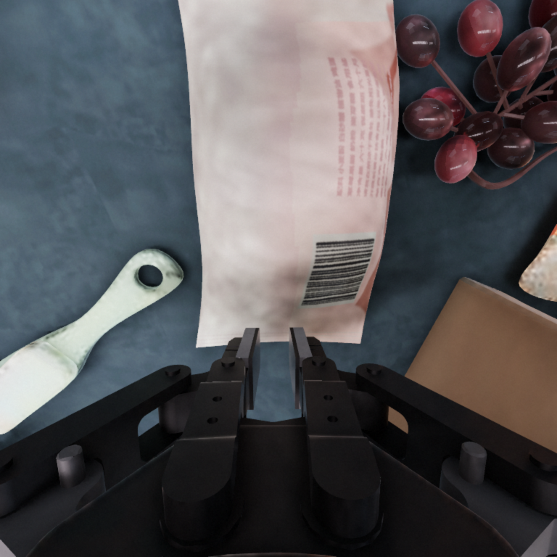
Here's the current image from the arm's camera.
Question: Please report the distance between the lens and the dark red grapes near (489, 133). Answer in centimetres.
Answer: 14.7 cm.

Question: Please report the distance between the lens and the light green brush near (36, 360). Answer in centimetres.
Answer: 17.8 cm.

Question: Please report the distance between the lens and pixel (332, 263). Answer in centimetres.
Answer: 14.2 cm.

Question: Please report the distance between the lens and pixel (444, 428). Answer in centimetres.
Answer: 8.0 cm.

